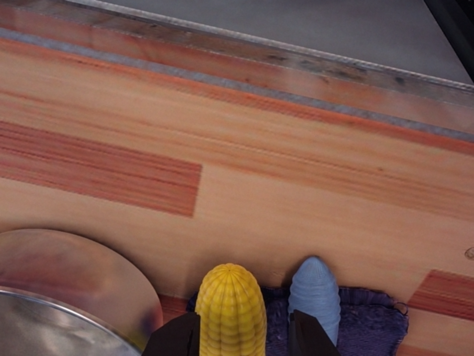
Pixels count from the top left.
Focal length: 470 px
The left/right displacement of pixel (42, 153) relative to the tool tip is 0.078 m to the left.
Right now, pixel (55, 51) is 0.121 m from the gripper tips.
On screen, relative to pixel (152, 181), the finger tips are lower.
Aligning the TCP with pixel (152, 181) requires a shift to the left.
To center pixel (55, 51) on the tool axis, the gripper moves 0.061 m to the left and 0.104 m up.
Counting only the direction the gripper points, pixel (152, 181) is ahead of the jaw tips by 0.027 m.
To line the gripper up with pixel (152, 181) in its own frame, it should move 0.034 m to the left and 0.053 m up.
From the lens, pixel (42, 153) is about 0.186 m away.
